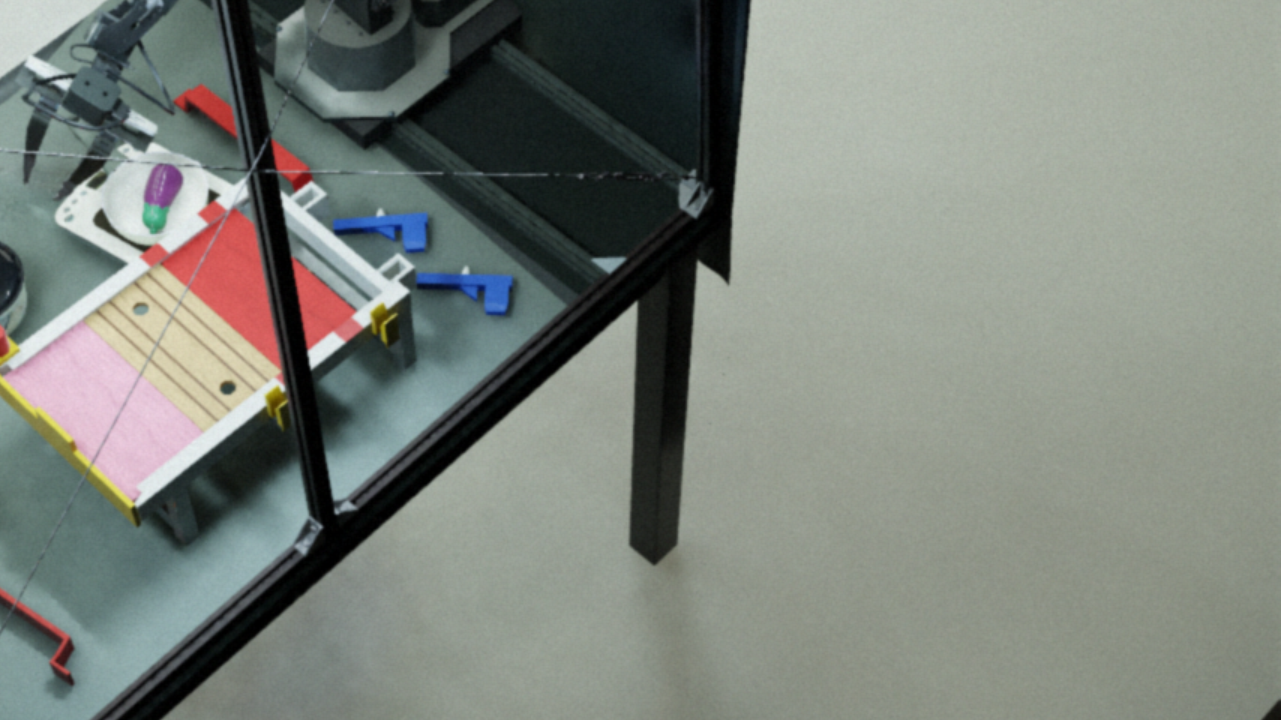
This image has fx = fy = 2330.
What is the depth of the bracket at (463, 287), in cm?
260.6
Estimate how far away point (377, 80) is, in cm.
268.2
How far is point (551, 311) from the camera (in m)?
2.57
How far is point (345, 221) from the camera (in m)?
2.63
